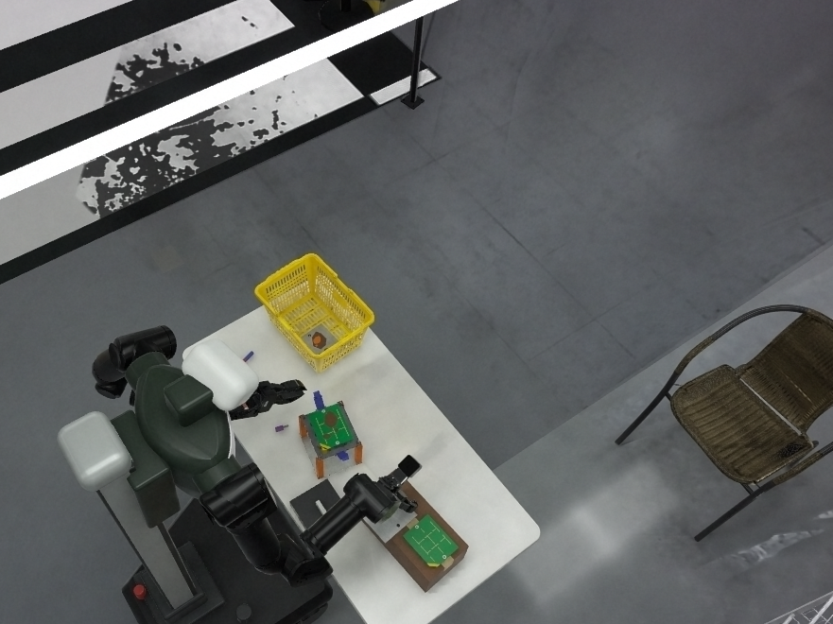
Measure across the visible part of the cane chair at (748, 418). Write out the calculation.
Physical size ≈ 54.0 cm
Edge pixels: (697, 344), (790, 478)
Size in the image = √((790 − 697)² + (478 − 344)²) = 163 px
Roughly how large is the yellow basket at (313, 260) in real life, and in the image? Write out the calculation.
Physical size ≈ 36.5 cm
Edge pixels: (279, 270), (352, 350)
Size in the image = √((352 − 279)² + (350 − 270)²) = 108 px
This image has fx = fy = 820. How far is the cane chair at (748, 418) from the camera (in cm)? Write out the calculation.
Depth = focal length × physical size ÷ size in the image = 820 × 54.0 ÷ 163 = 271.7 cm
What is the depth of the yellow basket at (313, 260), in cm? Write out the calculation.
Depth = focal length × physical size ÷ size in the image = 820 × 36.5 ÷ 108 = 277.1 cm
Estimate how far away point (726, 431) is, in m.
2.993
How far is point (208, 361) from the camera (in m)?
1.755
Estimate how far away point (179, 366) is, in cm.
355.9
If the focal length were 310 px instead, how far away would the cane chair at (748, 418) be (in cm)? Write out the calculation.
Depth = focal length × physical size ÷ size in the image = 310 × 54.0 ÷ 163 = 102.7 cm
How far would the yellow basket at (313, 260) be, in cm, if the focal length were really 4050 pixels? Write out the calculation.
Depth = focal length × physical size ÷ size in the image = 4050 × 36.5 ÷ 108 = 1368.8 cm
